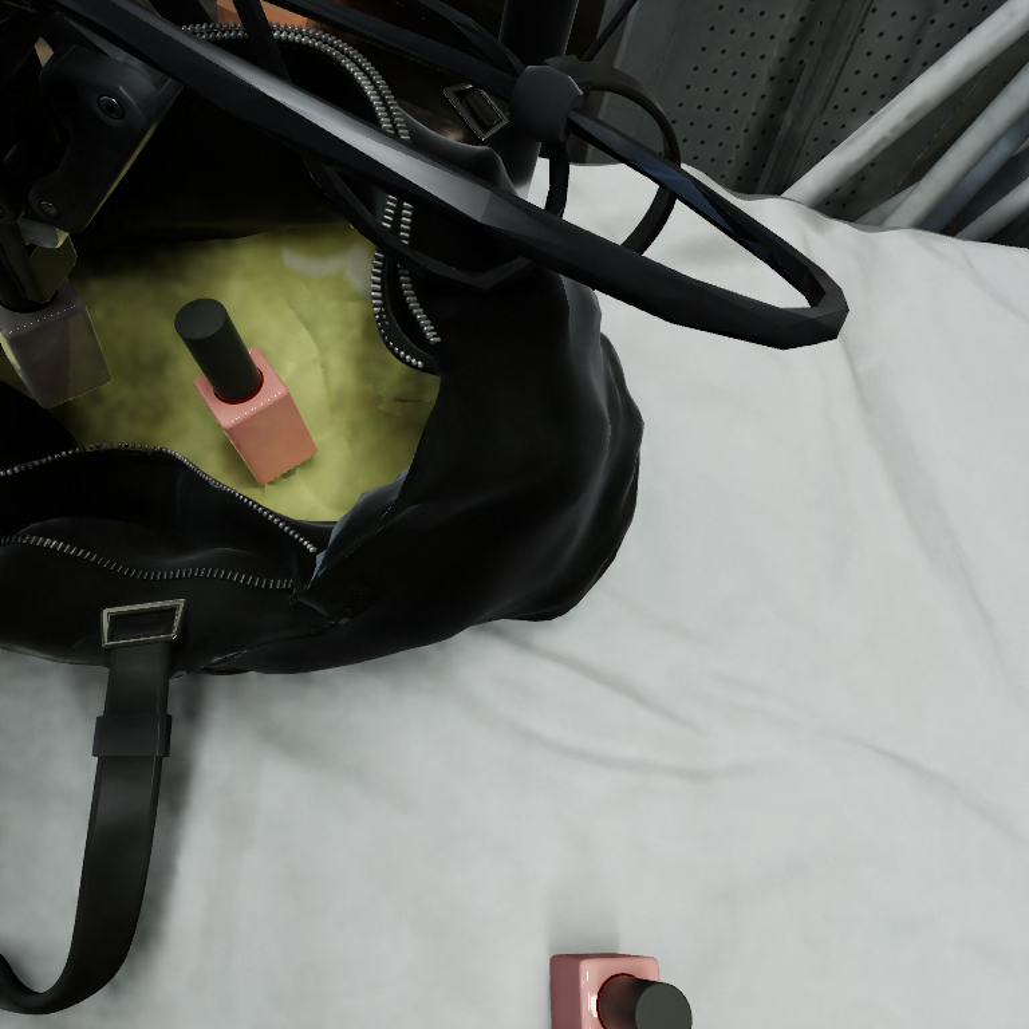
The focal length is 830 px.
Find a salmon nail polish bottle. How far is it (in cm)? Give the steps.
Position in the image: (259, 437)
Edges: (226, 435), (290, 392)
Size in pixels = sqrt((290 - 226)**2 + (435 - 392)**2) = 77 px
Physical size ~ 2.7 cm
Distance = focal length * physical size / size in pixels = 830 * 2.7 / 77 = 29.1 cm
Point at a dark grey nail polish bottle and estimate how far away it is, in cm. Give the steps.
Position in the image: (47, 342)
Edges: (9, 360), (93, 328)
Size in pixels = sqrt((93 - 9)**2 + (360 - 328)**2) = 90 px
Physical size ~ 3.2 cm
Distance = focal length * physical size / size in pixels = 830 * 3.2 / 90 = 29.5 cm
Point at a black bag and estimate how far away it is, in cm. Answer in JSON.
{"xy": [511, 390], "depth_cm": 22.6}
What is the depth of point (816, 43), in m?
0.906
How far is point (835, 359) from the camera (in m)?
0.459
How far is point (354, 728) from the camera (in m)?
0.331
